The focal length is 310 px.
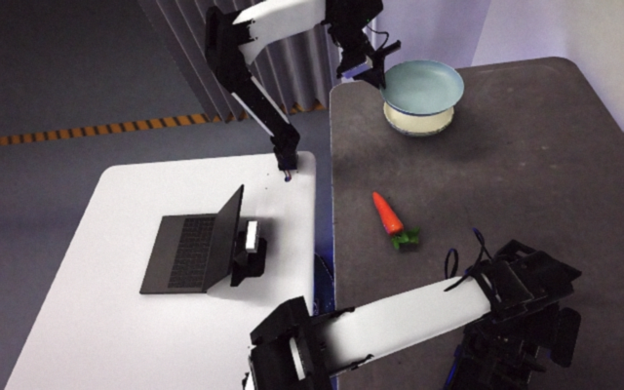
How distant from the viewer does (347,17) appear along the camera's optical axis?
64.6 centimetres

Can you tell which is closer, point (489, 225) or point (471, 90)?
point (489, 225)

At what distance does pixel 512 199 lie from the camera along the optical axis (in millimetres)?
771

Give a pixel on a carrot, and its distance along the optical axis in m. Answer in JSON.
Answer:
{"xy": [395, 225], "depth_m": 0.741}

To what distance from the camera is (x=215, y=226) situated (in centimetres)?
83.7

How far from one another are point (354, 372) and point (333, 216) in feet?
1.179

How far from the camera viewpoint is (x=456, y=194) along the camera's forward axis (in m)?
0.801

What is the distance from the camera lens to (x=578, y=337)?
1.981ft

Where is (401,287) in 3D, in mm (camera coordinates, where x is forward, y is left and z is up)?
(705, -202, -208)

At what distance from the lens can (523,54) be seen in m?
1.258

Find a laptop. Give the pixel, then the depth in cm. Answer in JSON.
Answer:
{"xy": [184, 263], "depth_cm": 80.4}

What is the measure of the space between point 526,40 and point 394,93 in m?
0.846

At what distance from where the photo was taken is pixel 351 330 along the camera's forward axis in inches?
11.35

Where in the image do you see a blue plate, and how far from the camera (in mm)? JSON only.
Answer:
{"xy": [413, 92], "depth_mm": 787}

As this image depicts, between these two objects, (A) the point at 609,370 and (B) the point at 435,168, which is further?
(B) the point at 435,168

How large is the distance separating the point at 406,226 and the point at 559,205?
0.361 m

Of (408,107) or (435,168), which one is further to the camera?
(435,168)

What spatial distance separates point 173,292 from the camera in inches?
30.30

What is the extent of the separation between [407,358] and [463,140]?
1.952 feet

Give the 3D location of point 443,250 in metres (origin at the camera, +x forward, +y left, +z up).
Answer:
(0.733, -0.308, -0.129)
